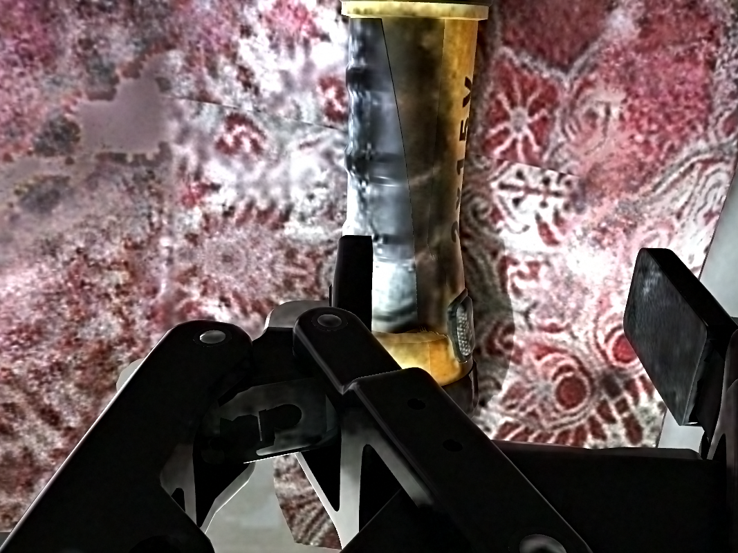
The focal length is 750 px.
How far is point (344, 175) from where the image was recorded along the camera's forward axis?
0.935 feet

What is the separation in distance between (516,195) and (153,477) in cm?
22.4

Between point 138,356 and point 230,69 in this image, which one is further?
point 138,356

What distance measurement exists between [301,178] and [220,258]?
4.7 centimetres

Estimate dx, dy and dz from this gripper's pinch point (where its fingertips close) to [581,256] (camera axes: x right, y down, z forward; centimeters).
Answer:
(5.2, -0.7, 11.5)

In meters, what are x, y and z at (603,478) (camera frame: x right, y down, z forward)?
(0.030, 0.026, 0.097)

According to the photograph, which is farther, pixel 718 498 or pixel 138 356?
pixel 138 356

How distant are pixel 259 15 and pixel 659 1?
0.453 ft

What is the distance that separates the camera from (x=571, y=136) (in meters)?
0.28

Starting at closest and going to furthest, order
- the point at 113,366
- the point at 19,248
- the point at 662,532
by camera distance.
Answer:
the point at 662,532 < the point at 19,248 < the point at 113,366

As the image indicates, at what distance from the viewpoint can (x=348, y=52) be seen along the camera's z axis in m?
0.27

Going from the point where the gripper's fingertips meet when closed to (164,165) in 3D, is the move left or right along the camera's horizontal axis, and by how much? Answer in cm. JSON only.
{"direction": "left", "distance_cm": 10.4}

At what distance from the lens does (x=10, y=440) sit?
11.30 inches

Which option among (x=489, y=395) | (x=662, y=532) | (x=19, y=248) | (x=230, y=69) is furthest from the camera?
(x=489, y=395)

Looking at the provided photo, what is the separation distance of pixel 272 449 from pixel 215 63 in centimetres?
18.6

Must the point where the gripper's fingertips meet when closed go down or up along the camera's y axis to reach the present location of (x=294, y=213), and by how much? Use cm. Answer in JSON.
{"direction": "up", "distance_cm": 2.3}

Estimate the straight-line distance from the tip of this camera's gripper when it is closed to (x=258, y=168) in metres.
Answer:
0.14

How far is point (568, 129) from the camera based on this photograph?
277 millimetres

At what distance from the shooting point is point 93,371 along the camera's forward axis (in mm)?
292

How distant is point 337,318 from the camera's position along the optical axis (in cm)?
12.4

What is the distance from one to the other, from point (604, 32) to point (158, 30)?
0.15 metres

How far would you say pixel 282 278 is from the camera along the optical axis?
0.30 metres

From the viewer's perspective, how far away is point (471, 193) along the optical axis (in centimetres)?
29.4

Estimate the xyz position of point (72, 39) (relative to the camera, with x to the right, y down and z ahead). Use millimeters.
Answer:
(-95, -76, 240)

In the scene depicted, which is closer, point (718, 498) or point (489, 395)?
point (718, 498)

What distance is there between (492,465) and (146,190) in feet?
0.71

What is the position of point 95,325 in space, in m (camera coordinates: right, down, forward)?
(-0.105, 0.019, 0.285)
